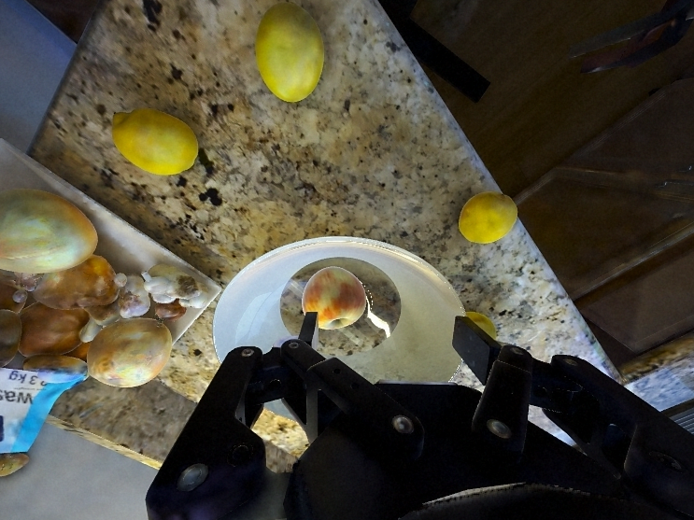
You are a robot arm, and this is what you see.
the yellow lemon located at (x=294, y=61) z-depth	8in
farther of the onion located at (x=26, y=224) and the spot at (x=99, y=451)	the spot at (x=99, y=451)
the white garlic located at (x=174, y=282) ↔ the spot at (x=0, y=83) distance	35in
